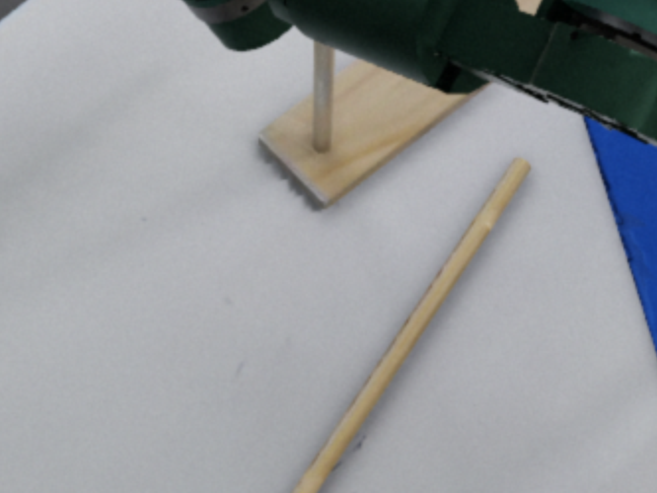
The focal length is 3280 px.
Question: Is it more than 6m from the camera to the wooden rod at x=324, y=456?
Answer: No.

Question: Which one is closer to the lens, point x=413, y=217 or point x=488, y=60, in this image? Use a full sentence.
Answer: Looking at point x=413, y=217 and point x=488, y=60, the camera sits closer to point x=488, y=60.

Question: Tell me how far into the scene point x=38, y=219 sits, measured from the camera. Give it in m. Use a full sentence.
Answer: The z-distance from the camera to point x=38, y=219 is 2.47m.

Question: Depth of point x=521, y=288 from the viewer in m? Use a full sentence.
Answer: Relative to the camera, point x=521, y=288 sits at a depth of 2.45m.

